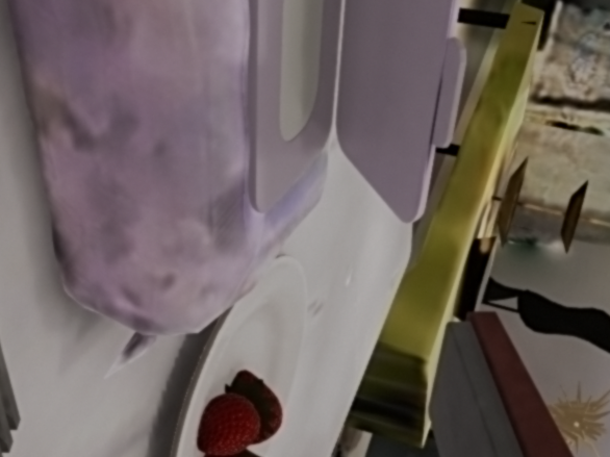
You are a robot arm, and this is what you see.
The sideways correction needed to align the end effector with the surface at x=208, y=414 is 1.4 centimetres to the left.
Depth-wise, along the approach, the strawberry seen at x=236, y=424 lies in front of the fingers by 15.3 centimetres.
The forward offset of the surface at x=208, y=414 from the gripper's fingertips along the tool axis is 15.8 centimetres.
